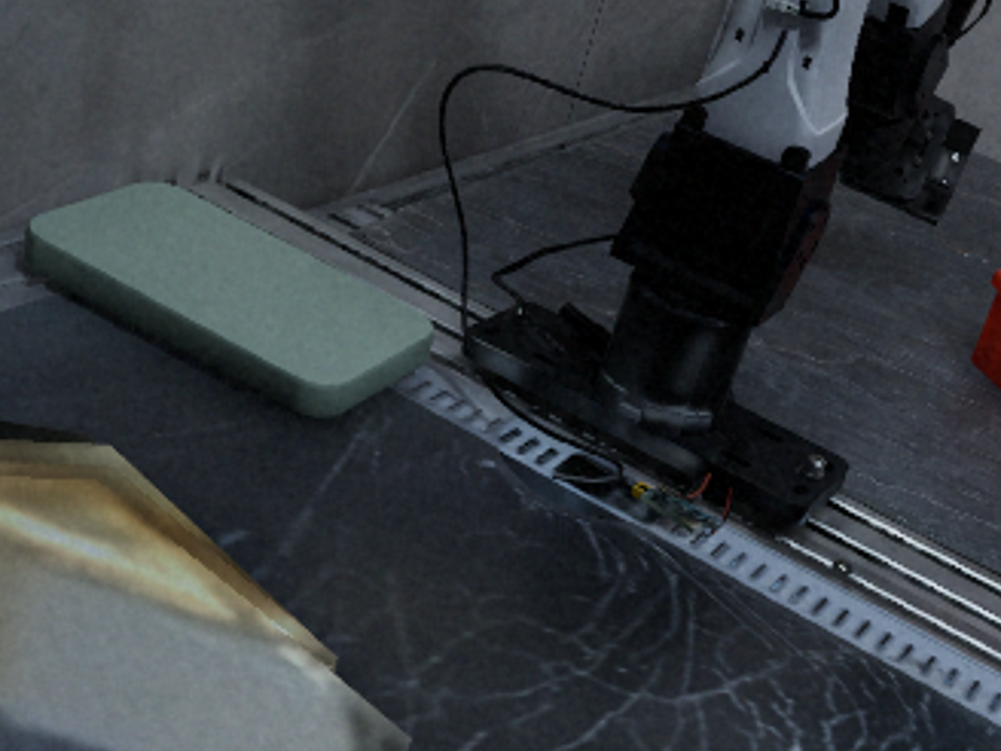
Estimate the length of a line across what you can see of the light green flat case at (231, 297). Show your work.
True size ≈ 19.2 cm
Opposite edges: (58, 207), (393, 381)
Apparent size = sqrt((393 - 58)^2 + (381 - 207)^2) = 377 px
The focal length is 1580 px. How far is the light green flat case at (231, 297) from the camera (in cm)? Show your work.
Depth = focal length * true size / apparent size = 1580 * 19.2 / 377 = 80.5 cm
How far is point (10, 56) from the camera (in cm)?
75.9
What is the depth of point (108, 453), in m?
0.602
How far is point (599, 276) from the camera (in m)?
0.973
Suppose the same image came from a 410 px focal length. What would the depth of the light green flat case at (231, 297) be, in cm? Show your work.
Depth = focal length * true size / apparent size = 410 * 19.2 / 377 = 20.9 cm
